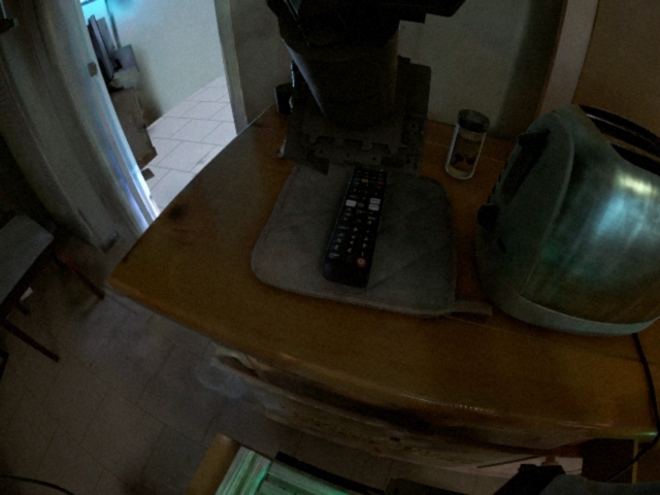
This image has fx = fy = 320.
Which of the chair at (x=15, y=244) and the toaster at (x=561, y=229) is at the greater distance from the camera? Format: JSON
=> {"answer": "chair"}
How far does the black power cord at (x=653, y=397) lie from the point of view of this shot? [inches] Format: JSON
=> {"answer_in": 7.4}
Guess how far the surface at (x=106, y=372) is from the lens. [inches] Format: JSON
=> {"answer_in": 41.2}
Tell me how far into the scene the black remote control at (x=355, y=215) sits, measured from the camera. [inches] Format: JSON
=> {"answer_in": 12.7}
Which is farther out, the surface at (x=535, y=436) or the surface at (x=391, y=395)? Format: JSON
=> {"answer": "surface at (x=535, y=436)"}
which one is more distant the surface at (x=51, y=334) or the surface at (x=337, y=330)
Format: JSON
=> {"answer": "surface at (x=51, y=334)"}
